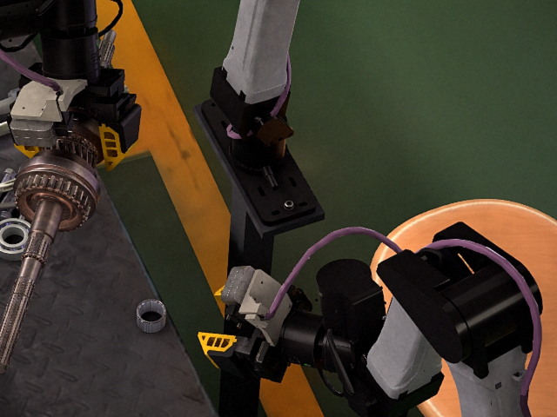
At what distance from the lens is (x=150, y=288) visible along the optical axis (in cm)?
202.1

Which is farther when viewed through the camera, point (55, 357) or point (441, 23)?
point (441, 23)

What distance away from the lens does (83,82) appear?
1.741 m

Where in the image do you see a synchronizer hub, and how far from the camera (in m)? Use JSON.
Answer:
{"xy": [61, 169], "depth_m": 1.732}

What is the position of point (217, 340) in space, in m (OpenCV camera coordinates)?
(-0.065, 0.140, 1.909)

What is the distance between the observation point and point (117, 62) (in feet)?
10.304

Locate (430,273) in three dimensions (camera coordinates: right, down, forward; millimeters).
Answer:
(135, 57, 1589)

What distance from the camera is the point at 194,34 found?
3.193m

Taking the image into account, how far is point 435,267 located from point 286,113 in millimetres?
1476

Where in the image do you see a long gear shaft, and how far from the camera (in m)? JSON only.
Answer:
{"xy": [38, 255], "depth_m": 1.704}

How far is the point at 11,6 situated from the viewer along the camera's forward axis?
5.529 feet

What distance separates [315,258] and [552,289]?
606mm

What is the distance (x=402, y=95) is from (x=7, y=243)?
1.246 metres

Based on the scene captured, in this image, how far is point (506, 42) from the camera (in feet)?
10.590

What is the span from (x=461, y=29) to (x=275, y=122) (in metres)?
1.287

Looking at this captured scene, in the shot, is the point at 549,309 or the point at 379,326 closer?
the point at 379,326

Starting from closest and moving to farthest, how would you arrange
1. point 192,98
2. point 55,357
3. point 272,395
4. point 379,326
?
1. point 379,326
2. point 55,357
3. point 272,395
4. point 192,98

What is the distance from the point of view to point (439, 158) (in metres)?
3.053

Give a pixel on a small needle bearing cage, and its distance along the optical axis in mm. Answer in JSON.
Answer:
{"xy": [143, 326], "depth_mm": 1975}

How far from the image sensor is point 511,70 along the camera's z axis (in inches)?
125.44
